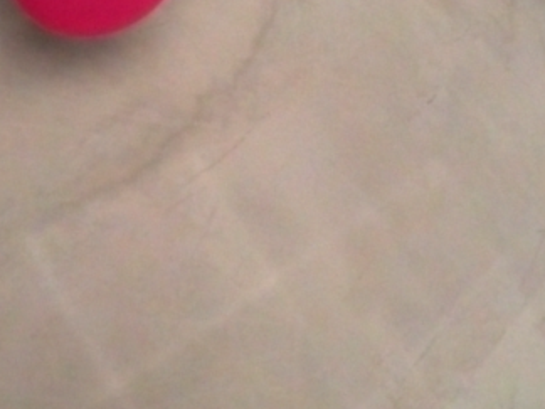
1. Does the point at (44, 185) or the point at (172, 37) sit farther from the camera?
the point at (172, 37)
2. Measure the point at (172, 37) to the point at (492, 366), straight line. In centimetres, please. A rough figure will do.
16 centimetres
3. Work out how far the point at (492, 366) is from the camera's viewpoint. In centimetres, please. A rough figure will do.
19 centimetres
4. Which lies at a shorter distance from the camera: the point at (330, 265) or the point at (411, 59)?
the point at (330, 265)
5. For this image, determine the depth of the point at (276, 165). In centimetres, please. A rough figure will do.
18 centimetres
